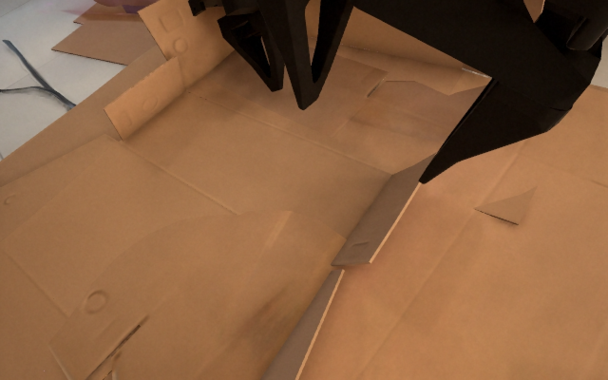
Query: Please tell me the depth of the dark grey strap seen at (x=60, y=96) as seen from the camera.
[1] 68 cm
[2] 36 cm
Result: 1
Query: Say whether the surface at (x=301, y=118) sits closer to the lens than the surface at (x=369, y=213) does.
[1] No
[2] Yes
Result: 1
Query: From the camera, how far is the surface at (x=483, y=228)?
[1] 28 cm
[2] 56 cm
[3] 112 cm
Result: 1
